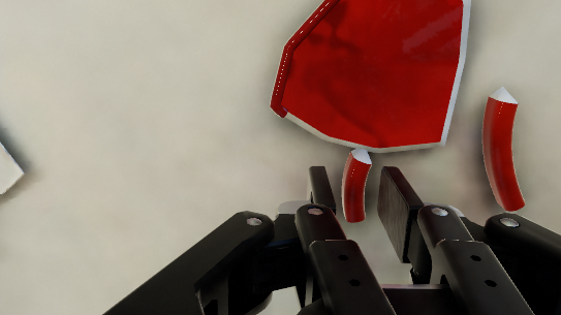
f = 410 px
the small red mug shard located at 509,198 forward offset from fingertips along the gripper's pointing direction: 0.6 cm
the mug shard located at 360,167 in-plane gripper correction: right: 0.5 cm, then up: 0.7 cm
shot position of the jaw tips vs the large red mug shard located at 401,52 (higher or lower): lower
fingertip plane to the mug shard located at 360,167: 0.6 cm
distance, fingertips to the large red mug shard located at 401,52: 5.9 cm
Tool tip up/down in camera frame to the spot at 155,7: up
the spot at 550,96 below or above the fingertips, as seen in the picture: above
